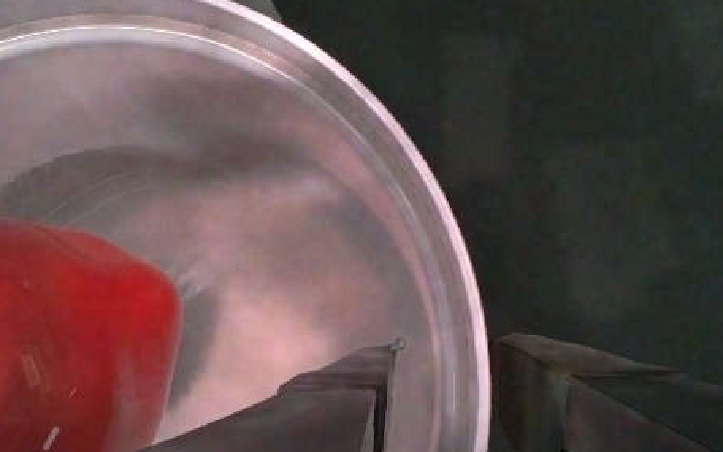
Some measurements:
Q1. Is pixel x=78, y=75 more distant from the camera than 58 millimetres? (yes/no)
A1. yes

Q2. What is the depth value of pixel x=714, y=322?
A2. approx. 138 millimetres

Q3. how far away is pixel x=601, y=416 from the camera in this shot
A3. approx. 70 millimetres

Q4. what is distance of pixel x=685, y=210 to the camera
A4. approx. 144 millimetres

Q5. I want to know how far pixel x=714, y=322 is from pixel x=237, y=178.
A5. approx. 104 millimetres

